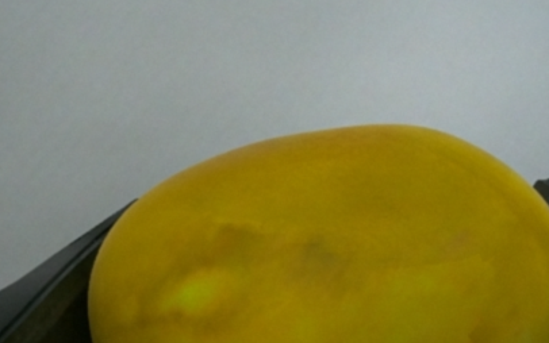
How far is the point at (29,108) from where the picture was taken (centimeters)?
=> 23.6 centimeters
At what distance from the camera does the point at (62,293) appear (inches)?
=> 4.3 inches
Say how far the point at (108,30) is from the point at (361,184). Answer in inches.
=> 5.9 inches
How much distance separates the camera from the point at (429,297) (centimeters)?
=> 9.4 centimeters
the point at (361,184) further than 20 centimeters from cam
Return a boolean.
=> false
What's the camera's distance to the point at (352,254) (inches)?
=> 3.8 inches
